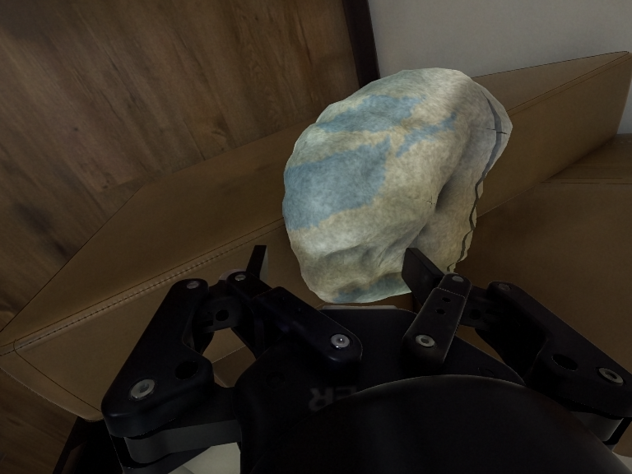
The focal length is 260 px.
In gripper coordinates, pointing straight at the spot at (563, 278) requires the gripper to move down.
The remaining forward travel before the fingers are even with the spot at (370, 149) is 0.2 in.
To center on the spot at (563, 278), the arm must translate right.
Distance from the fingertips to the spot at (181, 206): 10.5 in.
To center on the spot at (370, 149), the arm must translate right.
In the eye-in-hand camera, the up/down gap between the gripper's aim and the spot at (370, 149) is 2.5 in up.
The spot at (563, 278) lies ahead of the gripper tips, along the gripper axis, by 5.3 in.
